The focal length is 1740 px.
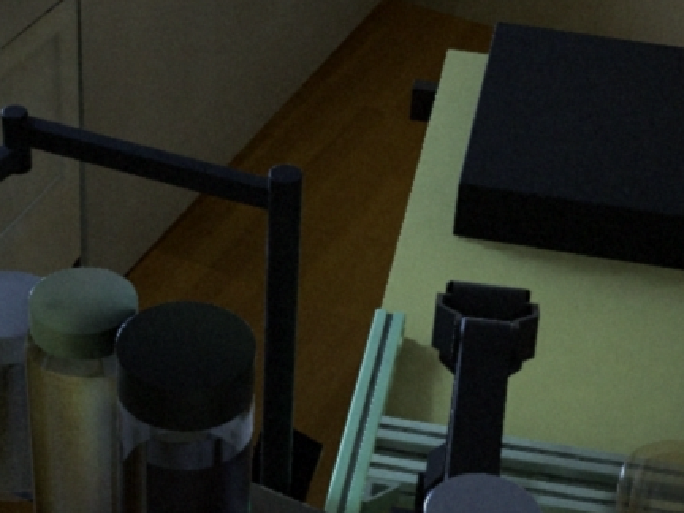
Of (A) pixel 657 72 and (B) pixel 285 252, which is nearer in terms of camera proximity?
(B) pixel 285 252

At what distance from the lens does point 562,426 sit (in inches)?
81.66

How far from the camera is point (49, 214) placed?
3.126m

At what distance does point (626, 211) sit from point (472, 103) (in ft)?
1.387

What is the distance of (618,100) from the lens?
2488 mm

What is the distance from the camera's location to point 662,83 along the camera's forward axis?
2.532 m

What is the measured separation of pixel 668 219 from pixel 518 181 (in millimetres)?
205

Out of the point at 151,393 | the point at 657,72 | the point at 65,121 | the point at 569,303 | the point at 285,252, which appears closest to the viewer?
the point at 151,393

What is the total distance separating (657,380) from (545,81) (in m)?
0.560

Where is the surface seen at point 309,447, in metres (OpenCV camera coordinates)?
(-0.038, 0.220, 2.006)

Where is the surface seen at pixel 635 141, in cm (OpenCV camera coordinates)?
(40.7, -15.9, 240.7)

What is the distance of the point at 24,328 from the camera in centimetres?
68.9

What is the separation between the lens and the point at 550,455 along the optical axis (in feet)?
6.515

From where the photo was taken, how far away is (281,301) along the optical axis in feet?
5.800

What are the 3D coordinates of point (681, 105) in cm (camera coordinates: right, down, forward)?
(48.7, -21.7, 248.7)

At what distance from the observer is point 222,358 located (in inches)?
24.95

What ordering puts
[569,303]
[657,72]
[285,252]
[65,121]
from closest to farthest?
1. [285,252]
2. [569,303]
3. [657,72]
4. [65,121]

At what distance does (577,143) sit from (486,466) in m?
1.206

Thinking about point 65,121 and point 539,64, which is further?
point 65,121

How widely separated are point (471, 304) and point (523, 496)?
754 mm

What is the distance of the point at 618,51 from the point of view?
2596mm

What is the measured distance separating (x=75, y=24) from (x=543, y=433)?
1309 mm

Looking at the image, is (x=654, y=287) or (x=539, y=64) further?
(x=539, y=64)
